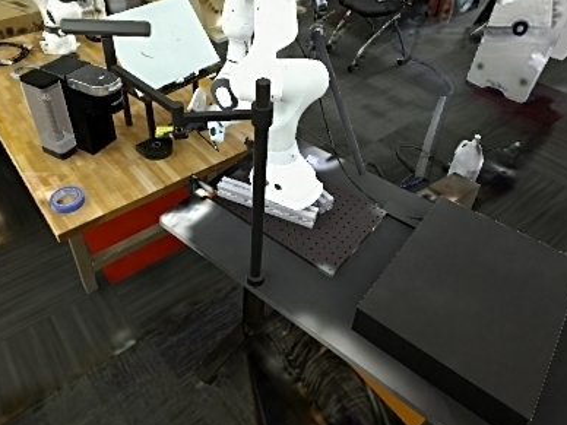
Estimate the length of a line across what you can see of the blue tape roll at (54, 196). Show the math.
Real size ≈ 10.9 cm
Edge pixels: (49, 199), (84, 199)
Apparent size = 84 − 49 = 35 px
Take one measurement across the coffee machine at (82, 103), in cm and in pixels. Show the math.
Real size ≈ 32.6 cm
Edge pixels: (81, 59), (84, 150)
Apparent size = √((84 − 81)² + (150 − 59)²) = 91 px
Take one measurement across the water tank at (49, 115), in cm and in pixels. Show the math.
Real size ≈ 12.5 cm
Edge pixels: (33, 120), (67, 111)
Apparent size = √((67 − 33)² + (120 − 111)²) = 35 px
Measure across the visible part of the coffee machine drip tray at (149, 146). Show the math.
Real size ≈ 13.6 cm
Edge pixels: (136, 148), (173, 148)
Apparent size = 173 − 136 = 37 px
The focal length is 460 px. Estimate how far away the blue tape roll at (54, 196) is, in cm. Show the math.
Distance = focal length × real size / apparent size = 460 × 10.9 / 35 = 143.3 cm
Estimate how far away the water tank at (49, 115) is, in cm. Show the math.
Distance = focal length × real size / apparent size = 460 × 12.5 / 35 = 164.3 cm
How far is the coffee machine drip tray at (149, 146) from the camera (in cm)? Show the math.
Distance = focal length × real size / apparent size = 460 × 13.6 / 37 = 169.1 cm
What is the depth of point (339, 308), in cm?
111.1
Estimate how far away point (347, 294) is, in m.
1.14
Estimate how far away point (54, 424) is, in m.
1.64
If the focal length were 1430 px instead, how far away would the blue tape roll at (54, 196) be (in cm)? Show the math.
Distance = focal length × real size / apparent size = 1430 × 10.9 / 35 = 445.3 cm
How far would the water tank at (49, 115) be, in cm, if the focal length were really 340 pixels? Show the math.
Distance = focal length × real size / apparent size = 340 × 12.5 / 35 = 121.4 cm
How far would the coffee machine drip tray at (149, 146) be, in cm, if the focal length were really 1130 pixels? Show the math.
Distance = focal length × real size / apparent size = 1130 × 13.6 / 37 = 415.4 cm
